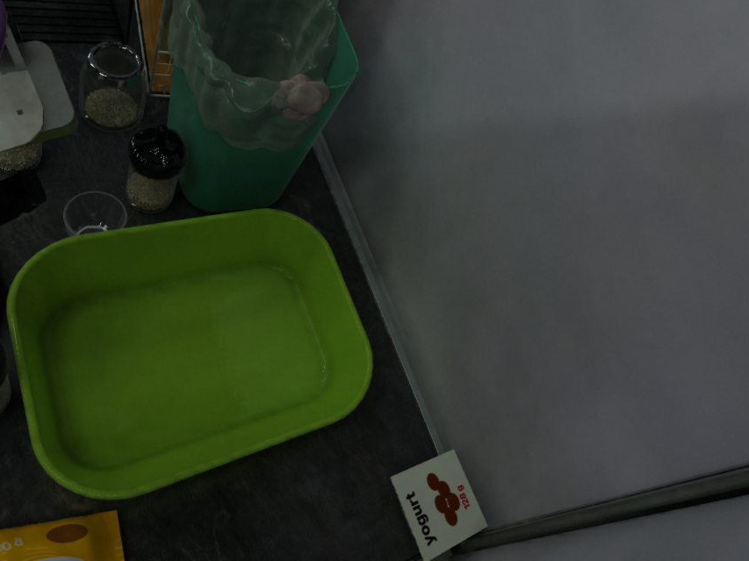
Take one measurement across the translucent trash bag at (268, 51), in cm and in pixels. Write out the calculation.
Physical span ≈ 19.1 cm
Opposite edges: (167, 44), (333, 57)
Span in the image = sqrt((333 - 167)^2 + (57 - 44)^2) = 167 px
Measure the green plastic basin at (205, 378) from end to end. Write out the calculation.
Physical span ≈ 36.3 cm
Opposite edges: (22, 396), (342, 277)
Span in the image = sqrt((342 - 22)^2 + (396 - 277)^2) = 341 px
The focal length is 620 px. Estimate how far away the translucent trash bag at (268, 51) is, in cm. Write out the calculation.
Depth = focal length * physical span / span in the image = 620 * 19.1 / 167 = 70.9 cm
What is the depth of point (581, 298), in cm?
62.2
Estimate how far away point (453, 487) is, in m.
0.759
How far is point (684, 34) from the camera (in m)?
0.498
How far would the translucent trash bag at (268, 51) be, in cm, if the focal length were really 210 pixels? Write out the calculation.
Depth = focal length * physical span / span in the image = 210 * 19.1 / 167 = 24.0 cm
